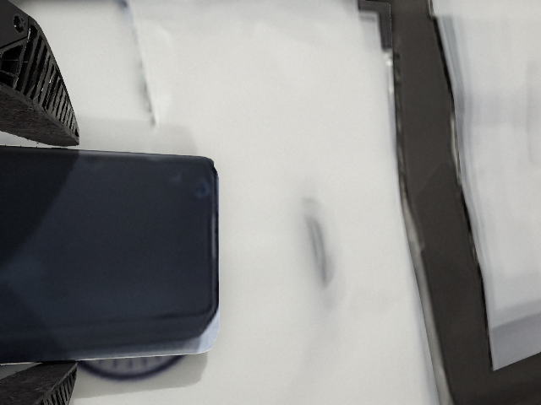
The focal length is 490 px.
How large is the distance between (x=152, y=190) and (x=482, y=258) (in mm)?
204

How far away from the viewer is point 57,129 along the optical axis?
0.162 meters

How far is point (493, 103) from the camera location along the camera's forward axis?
30.2 cm

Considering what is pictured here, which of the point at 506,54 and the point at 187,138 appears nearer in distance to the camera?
the point at 187,138

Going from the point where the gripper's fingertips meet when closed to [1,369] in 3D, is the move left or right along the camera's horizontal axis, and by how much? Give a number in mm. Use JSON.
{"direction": "left", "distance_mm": 29}

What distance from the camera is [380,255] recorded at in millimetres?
259

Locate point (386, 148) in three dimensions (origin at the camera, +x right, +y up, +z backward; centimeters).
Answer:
(6.3, 3.0, -26.6)

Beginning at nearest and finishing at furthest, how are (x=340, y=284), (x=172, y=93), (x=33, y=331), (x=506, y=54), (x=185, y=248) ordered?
(x=33, y=331) → (x=185, y=248) → (x=172, y=93) → (x=340, y=284) → (x=506, y=54)

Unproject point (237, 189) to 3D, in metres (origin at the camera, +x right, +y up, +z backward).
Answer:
(-0.016, 0.006, -0.236)

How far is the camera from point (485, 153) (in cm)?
29.8

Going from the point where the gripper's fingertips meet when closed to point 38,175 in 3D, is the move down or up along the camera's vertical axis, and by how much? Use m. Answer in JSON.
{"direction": "up", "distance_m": 0.029}

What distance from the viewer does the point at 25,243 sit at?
6.86 inches

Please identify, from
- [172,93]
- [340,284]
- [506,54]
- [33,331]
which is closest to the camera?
[33,331]

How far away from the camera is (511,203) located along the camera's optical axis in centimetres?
30.4

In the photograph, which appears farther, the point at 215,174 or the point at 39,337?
the point at 215,174

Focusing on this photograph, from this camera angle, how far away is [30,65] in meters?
0.140

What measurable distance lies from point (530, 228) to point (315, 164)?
0.157 metres

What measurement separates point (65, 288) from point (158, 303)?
0.034 metres

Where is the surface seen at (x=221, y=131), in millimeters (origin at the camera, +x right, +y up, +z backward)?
(-23, 34, -233)

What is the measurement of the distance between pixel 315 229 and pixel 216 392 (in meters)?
0.091

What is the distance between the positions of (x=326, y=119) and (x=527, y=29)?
0.166 m

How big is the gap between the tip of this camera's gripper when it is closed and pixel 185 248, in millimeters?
42

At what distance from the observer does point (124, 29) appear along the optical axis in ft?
0.715

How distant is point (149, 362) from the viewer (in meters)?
0.208

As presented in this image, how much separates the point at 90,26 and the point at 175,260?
0.110 metres

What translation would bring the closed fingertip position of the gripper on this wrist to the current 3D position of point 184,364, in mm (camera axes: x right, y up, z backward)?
(38, -51, -17)

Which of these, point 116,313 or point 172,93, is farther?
point 172,93
